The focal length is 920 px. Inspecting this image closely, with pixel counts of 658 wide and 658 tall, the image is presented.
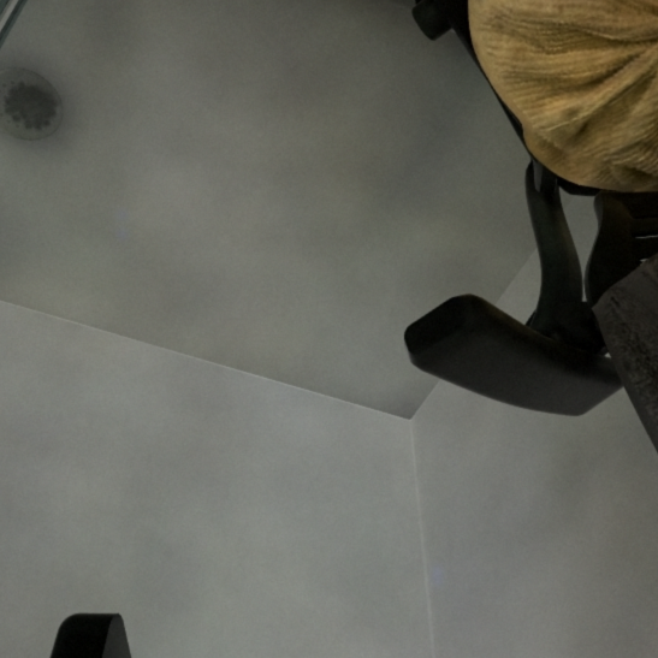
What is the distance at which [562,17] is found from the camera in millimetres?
596

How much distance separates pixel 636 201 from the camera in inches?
26.41

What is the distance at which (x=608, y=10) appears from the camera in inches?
23.25

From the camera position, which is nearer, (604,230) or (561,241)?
(604,230)

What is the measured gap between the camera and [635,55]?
60.4cm

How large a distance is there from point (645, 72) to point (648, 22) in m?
0.032

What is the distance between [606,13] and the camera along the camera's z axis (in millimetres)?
592

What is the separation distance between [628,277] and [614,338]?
46mm

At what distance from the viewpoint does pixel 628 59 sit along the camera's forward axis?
60.7 centimetres

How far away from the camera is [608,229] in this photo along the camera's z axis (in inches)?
25.06

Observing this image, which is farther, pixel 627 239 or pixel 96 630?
pixel 627 239

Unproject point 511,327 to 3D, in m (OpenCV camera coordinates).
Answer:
(0.097, -0.001, 0.485)

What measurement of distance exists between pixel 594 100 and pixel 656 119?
4.3 cm

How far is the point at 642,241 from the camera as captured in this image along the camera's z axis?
2.073ft

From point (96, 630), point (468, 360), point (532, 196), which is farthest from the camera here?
point (532, 196)

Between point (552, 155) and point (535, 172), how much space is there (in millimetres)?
75

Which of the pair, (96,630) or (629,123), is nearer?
(96,630)

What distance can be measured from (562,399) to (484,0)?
0.871 ft

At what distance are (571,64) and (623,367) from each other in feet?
0.698

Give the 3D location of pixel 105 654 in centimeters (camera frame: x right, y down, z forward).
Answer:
(-2.7, 3.9, 11.1)

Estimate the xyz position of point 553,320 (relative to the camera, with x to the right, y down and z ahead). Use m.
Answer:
(0.156, -0.006, 0.635)

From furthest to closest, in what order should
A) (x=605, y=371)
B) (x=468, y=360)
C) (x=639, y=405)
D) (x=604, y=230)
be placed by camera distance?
1. (x=604, y=230)
2. (x=605, y=371)
3. (x=639, y=405)
4. (x=468, y=360)

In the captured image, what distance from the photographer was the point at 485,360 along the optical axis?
0.490 metres
